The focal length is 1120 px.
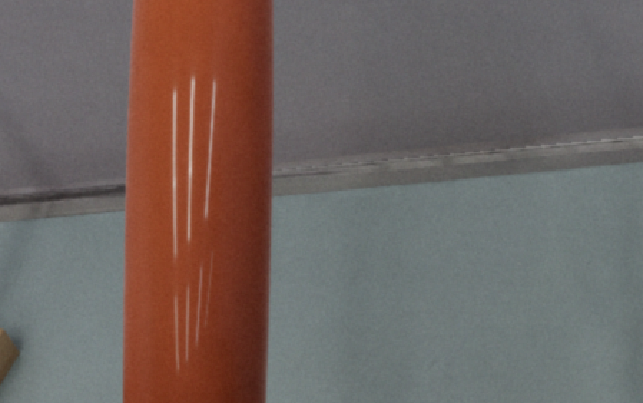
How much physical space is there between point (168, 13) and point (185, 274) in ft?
0.04

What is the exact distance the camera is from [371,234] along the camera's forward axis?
706mm

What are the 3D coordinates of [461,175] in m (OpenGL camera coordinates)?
(0.090, 0.016, -0.736)

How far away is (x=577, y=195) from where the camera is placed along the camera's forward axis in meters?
0.69

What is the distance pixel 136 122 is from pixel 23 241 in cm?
76.3

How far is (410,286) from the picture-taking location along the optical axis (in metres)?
0.67

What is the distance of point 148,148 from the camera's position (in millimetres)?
49

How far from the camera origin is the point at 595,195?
0.68m

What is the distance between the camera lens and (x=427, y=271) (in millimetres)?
676

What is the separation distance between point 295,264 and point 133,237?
65.8 cm

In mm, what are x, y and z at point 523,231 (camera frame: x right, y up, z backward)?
(119, -18, -678)

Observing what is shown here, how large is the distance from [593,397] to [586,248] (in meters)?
0.10

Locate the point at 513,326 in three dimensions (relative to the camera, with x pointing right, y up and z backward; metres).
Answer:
(0.107, -0.070, -0.636)

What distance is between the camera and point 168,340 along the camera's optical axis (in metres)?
0.05

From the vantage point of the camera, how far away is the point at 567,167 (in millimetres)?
718

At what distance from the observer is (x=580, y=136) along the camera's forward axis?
28.80 inches
